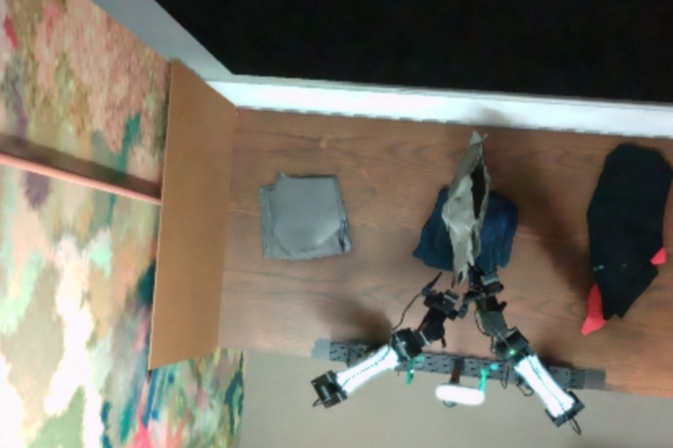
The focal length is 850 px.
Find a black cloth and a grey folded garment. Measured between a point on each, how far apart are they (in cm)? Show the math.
Black cloth: at (626, 183), depth ≈ 262.0 cm
Grey folded garment: at (299, 233), depth ≈ 278.1 cm
Offset in the image plane ≈ 102.2 cm
Depth offset = 278.1 − 262.0 = 16.1 cm
Total distance = √(offset in the image plane² + depth offset²) = √(102.2² + 16.1²) = 103.5 cm
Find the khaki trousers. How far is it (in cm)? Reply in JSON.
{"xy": [465, 230], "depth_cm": 234.8}
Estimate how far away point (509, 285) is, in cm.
270.2
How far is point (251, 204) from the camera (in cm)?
281.9
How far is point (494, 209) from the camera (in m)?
2.64
